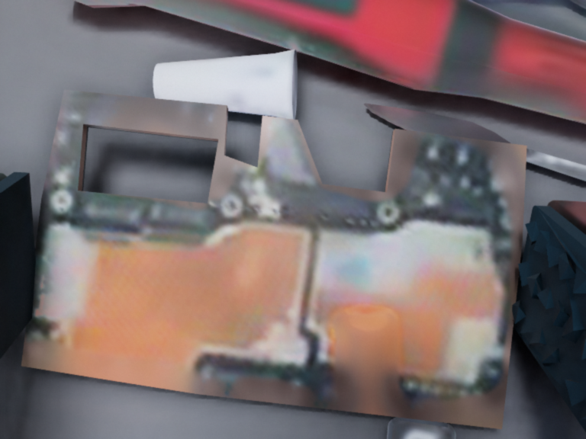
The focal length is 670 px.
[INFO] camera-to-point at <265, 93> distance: 10.4cm.
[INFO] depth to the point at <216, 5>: 10.6cm.
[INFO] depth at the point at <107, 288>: 9.4cm.
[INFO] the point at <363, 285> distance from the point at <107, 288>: 3.6cm.
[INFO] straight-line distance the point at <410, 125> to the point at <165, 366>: 5.4cm.
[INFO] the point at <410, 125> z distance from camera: 11.1cm.
